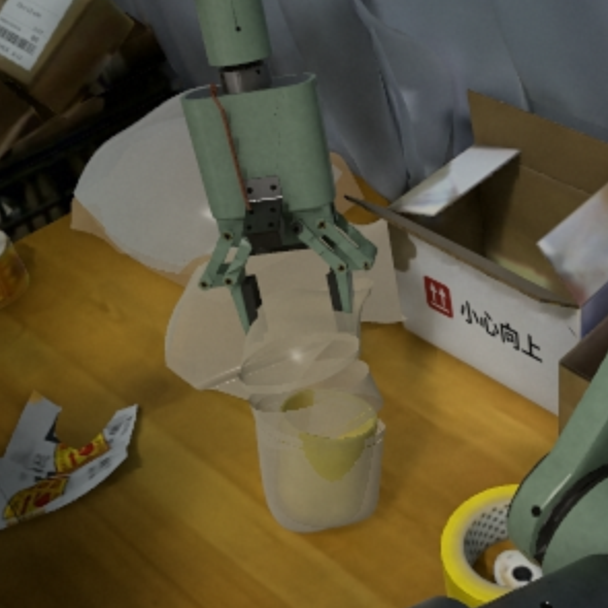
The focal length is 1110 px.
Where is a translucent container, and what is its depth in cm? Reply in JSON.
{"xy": [310, 345], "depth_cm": 90.8}
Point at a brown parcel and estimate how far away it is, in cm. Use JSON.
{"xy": [71, 44], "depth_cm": 127.8}
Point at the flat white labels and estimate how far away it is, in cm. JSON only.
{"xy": [40, 433], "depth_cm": 104.2}
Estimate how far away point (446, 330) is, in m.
1.042
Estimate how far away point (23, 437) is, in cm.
103.6
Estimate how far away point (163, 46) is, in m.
1.396
